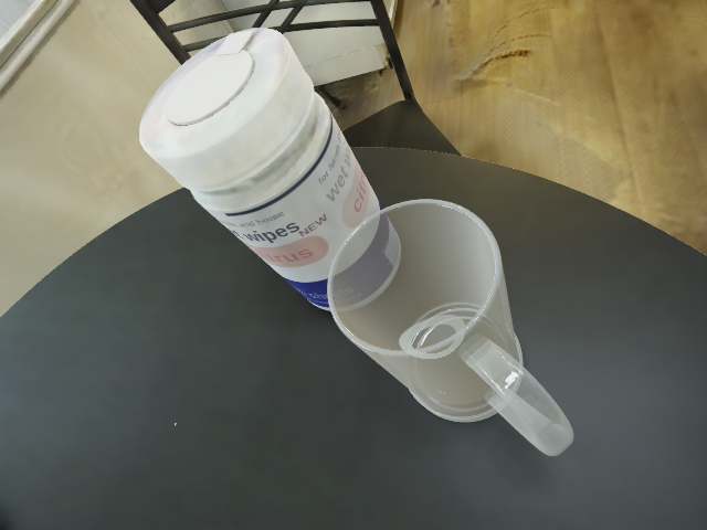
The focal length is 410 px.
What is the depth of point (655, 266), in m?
0.293
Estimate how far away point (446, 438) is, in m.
0.291
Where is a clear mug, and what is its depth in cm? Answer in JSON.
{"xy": [455, 357], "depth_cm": 18.2}
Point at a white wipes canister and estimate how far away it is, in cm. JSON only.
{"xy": [270, 109], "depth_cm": 21.3}
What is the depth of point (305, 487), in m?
0.313
